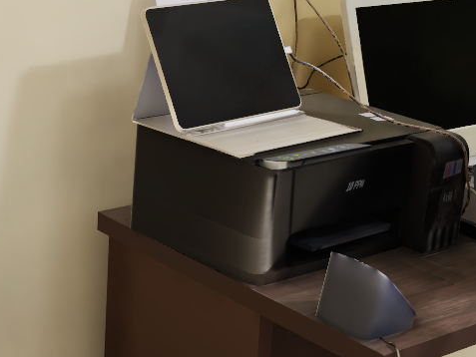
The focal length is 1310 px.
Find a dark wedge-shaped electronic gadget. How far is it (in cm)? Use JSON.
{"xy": [372, 314], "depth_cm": 161.7}
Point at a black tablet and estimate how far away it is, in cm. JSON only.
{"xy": [191, 41], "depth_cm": 186.8}
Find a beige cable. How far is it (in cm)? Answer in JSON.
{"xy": [287, 49], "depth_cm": 199.3}
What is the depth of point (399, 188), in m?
1.91
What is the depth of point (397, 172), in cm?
189.8
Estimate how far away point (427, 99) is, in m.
2.29
